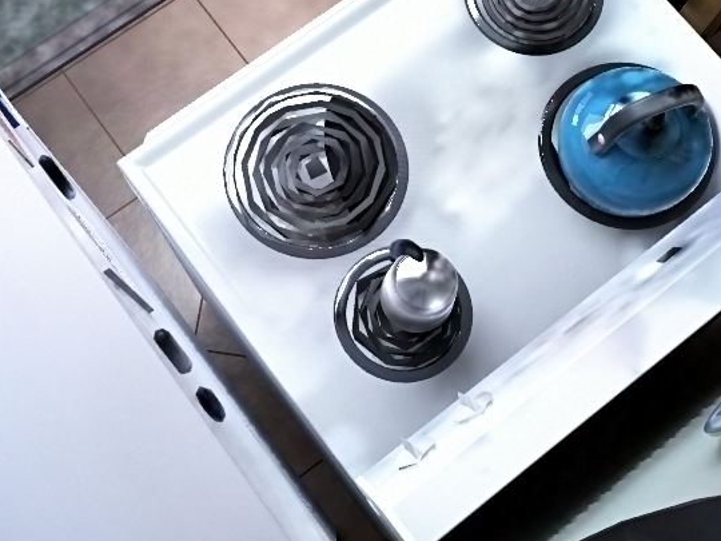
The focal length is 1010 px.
Between the blue kettle near (609, 187) and the spot at pixel (656, 534), the one that lies farther from the camera is the blue kettle near (609, 187).
A string stretched from the shiny silver container near (409, 305) to the blue kettle near (609, 187) would measure 0.31 meters.
The range from the camera to the shiny silver container near (409, 305) is 1.20 meters.
The spot at pixel (590, 257) lies at roughly 1.36 meters from the camera.
Looking through the camera, the spot at pixel (661, 374) is about 1.80 meters away.
From the lens, the spot at pixel (419, 88) is about 1.41 meters away.
The photo places the spot at pixel (451, 59) at a depth of 1.42 meters.
